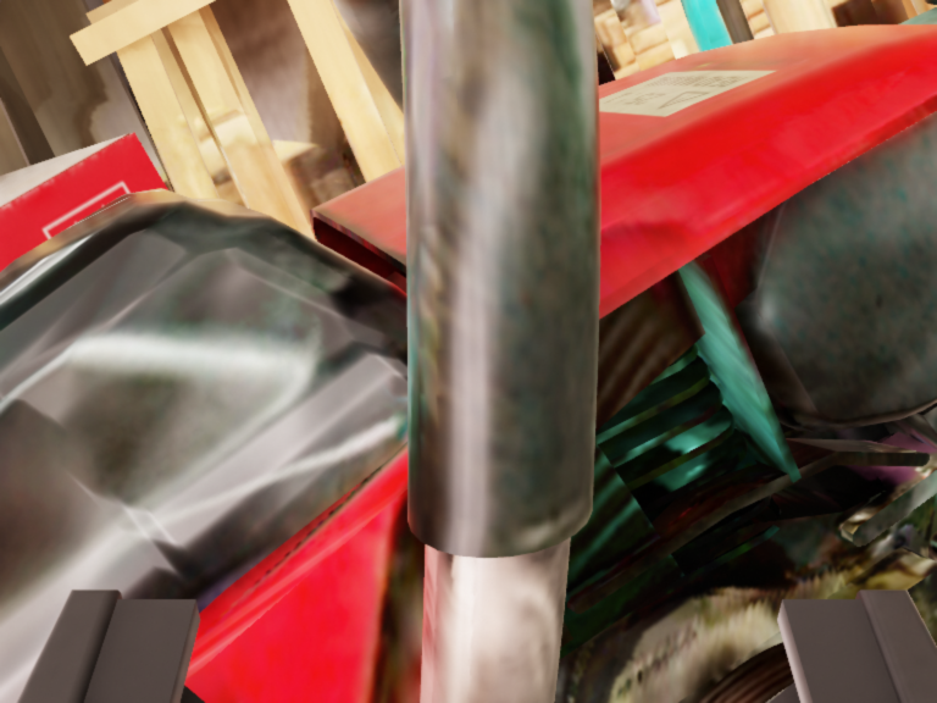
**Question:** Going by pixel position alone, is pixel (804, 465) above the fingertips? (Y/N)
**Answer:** Y

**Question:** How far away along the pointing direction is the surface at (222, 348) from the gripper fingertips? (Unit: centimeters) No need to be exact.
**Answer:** 6 cm

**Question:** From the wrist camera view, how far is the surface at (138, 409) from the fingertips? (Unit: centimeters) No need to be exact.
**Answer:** 8 cm

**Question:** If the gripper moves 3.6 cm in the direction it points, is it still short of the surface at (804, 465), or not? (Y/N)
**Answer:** Y

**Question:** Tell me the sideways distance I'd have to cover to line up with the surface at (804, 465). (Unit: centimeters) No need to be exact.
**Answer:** right: 6 cm

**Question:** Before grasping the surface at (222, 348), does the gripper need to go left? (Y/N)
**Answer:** Y

